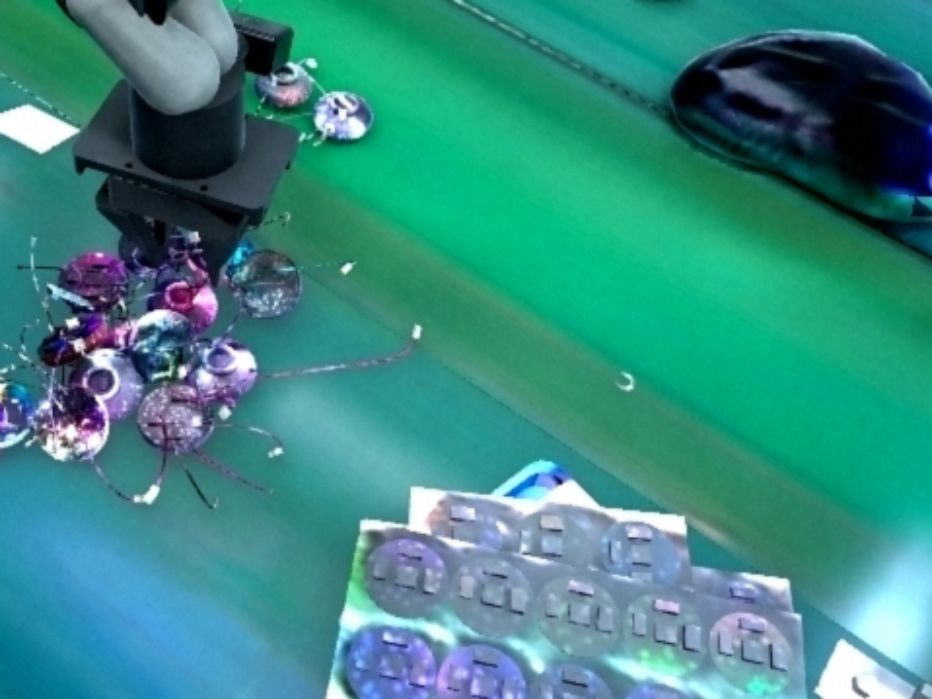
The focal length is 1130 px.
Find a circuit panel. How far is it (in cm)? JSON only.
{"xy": [635, 534], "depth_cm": 57.8}
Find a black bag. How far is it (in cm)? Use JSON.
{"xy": [750, 98], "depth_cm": 82.1}
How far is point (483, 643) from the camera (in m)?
0.530
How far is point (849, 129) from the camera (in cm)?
80.8
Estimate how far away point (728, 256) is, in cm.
77.4
